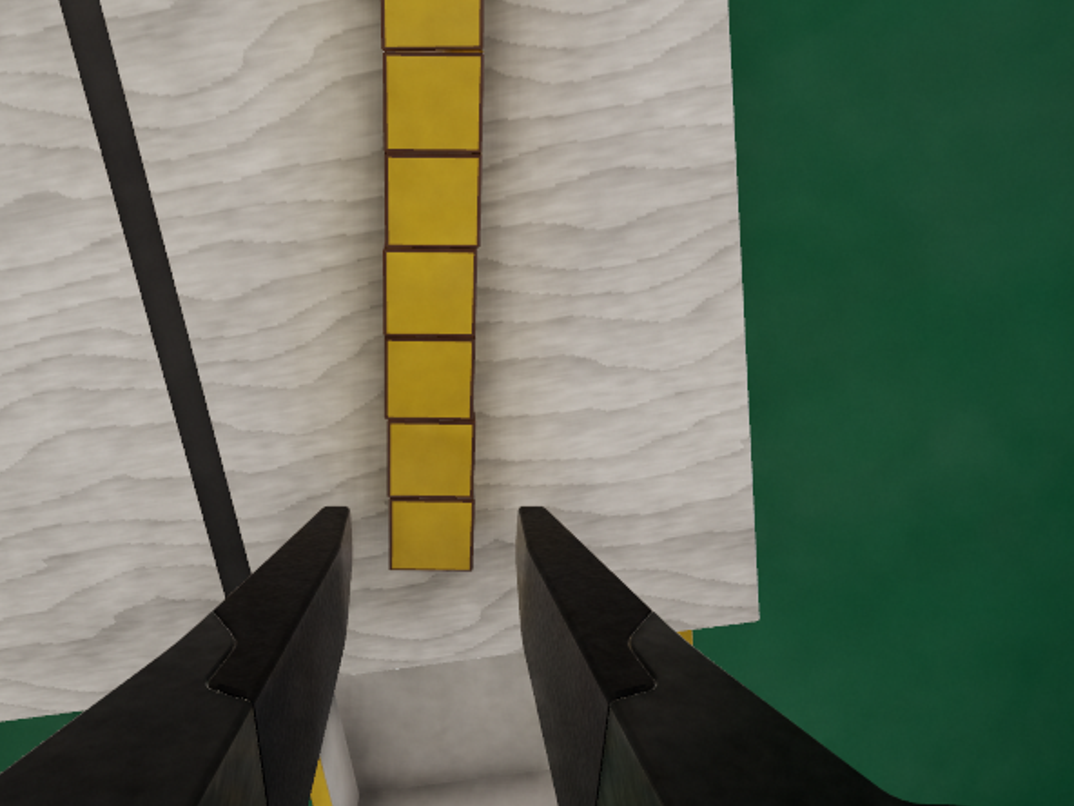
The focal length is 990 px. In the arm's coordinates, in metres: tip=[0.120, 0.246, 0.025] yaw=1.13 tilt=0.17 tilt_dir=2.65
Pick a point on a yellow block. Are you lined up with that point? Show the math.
Yellow block: at (430, 534)
Spot straight below the gripper: (434, 490)
Error right in the picture ≈ -0.001 m
Error up in the picture ≈ -0.008 m
Picture right, in the arm's axes = (cos(yaw), sin(yaw)) = (cos(1.13), sin(1.13)) = (0.427, 0.904)
Picture up, in the arm's axes = (-sin(yaw), cos(yaw)) = (-0.904, 0.427)
Move = error right * picture right + error up * picture up = -0.001 * (0.427, 0.904) + (-0.008) * (-0.904, 0.427) = (0.007, -0.004) m
New position = tip + move = (0.120, 0.246) + (0.007, -0.004) = (0.127, 0.242) m
Length of the move = sqrt(0.007^2 + (-0.004)^2) = 0.008 m
Lined up (within 0.02 m)? 0.008 < 0.02, so yes
